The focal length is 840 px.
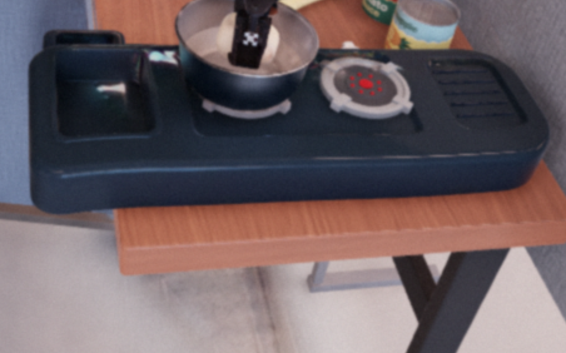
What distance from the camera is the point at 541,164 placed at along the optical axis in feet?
2.566

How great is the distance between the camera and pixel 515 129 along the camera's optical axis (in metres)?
0.739

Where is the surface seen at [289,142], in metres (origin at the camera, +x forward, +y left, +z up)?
(0.676, -0.006, 0.028)

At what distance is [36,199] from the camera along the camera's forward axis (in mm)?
634

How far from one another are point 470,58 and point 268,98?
0.245m

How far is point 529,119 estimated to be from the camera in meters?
0.754

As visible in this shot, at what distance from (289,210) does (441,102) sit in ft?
0.588

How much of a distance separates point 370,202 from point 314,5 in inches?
11.75

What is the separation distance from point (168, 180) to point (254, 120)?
0.310 feet

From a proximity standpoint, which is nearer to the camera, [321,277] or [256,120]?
[256,120]

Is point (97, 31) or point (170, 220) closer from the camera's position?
point (170, 220)

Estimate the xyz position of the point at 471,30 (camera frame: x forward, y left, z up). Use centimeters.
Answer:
(92.7, -21.0, 16.3)

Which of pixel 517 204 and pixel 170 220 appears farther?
pixel 517 204

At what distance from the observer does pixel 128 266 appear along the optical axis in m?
0.642

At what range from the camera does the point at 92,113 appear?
708 millimetres

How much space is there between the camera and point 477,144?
714 millimetres

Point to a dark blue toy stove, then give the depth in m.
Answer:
(442, 104), 0.748 m

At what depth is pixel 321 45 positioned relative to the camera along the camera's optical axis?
862 millimetres
